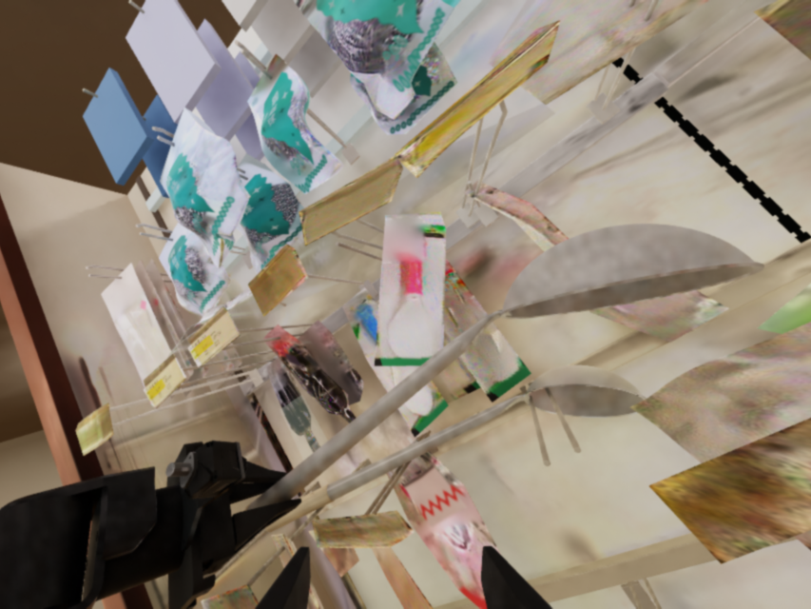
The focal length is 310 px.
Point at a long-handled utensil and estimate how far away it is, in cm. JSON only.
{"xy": [595, 383], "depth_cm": 32.4}
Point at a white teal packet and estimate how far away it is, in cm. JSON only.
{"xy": [215, 189], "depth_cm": 35.9}
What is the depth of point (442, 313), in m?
0.387
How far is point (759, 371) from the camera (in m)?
0.247
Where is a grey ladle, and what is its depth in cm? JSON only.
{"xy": [658, 270], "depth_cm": 13.5}
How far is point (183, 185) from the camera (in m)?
0.376
